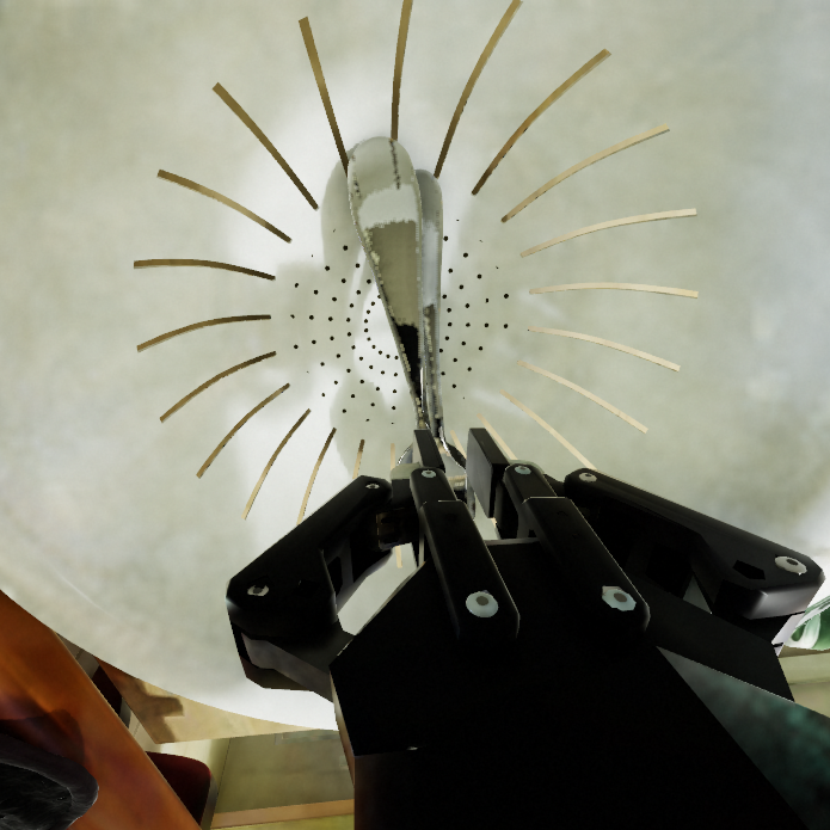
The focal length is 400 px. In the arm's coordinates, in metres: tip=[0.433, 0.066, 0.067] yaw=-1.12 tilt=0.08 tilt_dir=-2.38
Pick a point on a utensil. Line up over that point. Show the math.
Utensil: at (377, 160)
Going straight down, the gripper lands at: (439, 426)
Gap right in the image ≈ -0.025 m
Gap up in the image ≈ 0.105 m
Image right, in the arm's axes = (cos(yaw), sin(yaw)) = (cos(-1.12), sin(-1.12)) = (0.436, -0.900)
Image up, in the arm's axes = (-sin(yaw), cos(yaw)) = (0.900, 0.436)
Move = gap right × image right + gap up × image up = -0.025 × (0.436, -0.900) + 0.105 × (0.900, 0.436) = (0.084, 0.068) m
Goal = tip + move = (0.433, 0.066) + (0.084, 0.068) = (0.517, 0.134) m
Distance to move = √(0.084² + 0.068²) = 0.108 m
Already lined up (within 0.02 m)? 0.108 ≥ 0.02, so no
